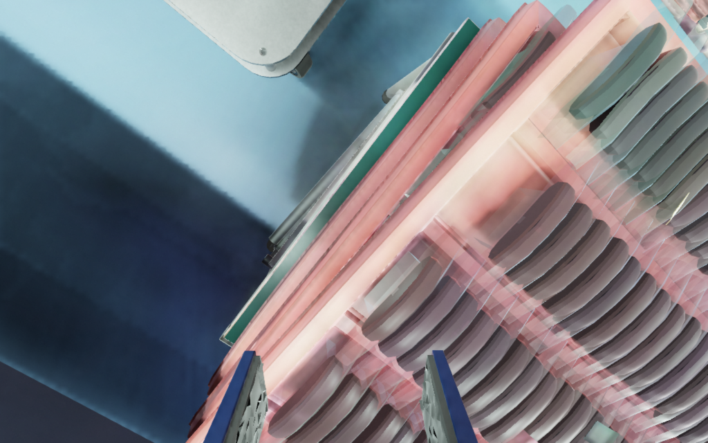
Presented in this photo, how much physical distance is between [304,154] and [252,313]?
1.850 ft

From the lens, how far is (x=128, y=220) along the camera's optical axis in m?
0.916

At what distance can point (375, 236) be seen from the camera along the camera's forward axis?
1.016 ft

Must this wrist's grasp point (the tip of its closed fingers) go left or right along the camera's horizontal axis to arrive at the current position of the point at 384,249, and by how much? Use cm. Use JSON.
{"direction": "right", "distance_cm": 3.1}

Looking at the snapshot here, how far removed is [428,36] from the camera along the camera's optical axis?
90.1cm

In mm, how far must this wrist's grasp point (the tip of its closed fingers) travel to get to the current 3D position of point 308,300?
257

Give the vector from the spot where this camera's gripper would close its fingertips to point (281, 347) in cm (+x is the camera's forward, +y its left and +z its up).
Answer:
(18.7, 6.4, -6.0)

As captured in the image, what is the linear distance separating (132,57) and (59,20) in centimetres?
18.0

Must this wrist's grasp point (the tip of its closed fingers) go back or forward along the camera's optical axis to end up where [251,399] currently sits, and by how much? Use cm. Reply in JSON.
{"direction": "back", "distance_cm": 1.8}

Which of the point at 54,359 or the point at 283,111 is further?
the point at 54,359

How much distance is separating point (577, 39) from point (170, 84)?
914mm

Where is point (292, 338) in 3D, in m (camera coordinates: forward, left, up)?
(0.300, 0.056, -0.106)

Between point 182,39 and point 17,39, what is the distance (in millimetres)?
391

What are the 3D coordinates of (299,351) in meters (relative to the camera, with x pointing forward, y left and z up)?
(0.298, 0.050, -0.117)

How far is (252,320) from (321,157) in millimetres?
571

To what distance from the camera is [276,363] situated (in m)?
0.297

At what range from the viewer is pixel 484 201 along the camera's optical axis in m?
0.315

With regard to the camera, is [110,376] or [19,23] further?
[110,376]

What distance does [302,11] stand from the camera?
0.536 m

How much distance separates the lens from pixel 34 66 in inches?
32.61

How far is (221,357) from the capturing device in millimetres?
1014

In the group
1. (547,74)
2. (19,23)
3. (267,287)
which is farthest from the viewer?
(19,23)

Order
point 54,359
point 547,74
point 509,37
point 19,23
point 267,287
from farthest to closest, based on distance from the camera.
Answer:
point 54,359 → point 19,23 → point 267,287 → point 509,37 → point 547,74

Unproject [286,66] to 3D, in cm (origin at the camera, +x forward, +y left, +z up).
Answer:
(62.5, 12.8, 29.3)

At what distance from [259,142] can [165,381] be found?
0.781m

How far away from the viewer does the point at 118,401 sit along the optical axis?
39.76 inches

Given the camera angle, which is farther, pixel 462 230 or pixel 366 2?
pixel 366 2
